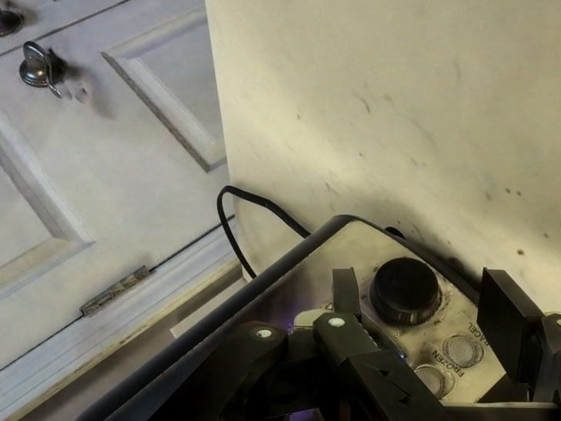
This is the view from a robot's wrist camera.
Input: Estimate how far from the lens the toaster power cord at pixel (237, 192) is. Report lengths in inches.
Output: 16.5
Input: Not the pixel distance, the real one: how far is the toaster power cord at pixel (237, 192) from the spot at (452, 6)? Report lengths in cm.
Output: 28.1
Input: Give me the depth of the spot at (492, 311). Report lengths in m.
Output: 0.151
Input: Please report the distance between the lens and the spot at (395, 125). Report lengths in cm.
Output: 21.3
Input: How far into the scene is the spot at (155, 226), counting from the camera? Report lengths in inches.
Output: 26.8
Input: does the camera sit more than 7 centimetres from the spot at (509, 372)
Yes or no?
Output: yes
